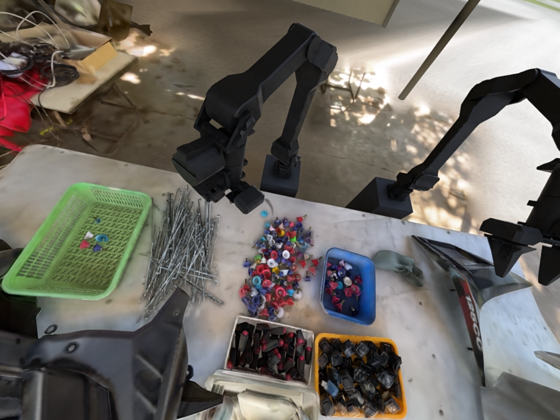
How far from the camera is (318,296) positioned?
0.55 metres

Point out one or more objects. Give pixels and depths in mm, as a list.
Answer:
- motorcycle fairing (474, 295): 561 mm
- black motorcycle panel (135, 361): 344 mm
- green plastic basket (18, 283): 396 mm

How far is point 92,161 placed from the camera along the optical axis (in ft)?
2.03

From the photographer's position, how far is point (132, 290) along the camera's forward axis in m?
0.48

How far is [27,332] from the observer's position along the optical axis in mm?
379

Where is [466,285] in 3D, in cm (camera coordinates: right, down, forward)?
(53.6, 21.8, 54.9)

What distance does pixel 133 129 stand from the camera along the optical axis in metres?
1.11

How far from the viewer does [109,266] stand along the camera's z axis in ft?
1.60

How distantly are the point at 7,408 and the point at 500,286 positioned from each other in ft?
3.83

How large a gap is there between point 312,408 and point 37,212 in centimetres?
84.3

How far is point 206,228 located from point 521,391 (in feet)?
2.82

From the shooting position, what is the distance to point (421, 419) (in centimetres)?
46.2

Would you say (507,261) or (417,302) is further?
(417,302)

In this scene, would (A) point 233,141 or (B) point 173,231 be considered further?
(B) point 173,231

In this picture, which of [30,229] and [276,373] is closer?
[276,373]

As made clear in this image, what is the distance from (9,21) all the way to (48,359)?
6.562ft

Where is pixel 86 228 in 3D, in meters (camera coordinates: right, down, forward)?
(-0.518, 0.050, 0.511)

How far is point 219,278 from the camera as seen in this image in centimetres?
53.1
